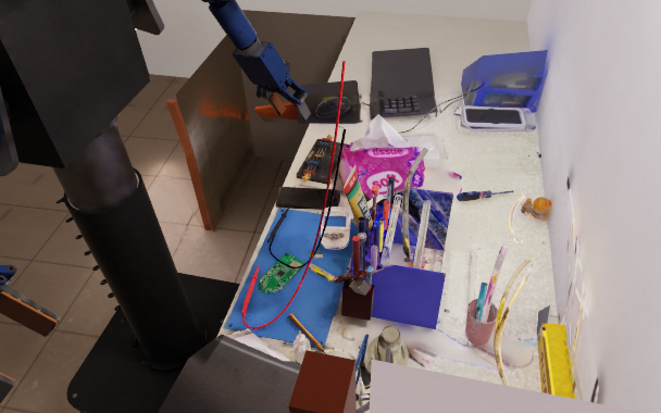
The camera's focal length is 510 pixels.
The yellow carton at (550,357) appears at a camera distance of 88.5 cm.
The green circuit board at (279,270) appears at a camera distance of 108.6 cm.
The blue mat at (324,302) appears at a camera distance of 102.4 cm.
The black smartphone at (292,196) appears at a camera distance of 125.2 cm.
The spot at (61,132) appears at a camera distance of 81.0 cm.
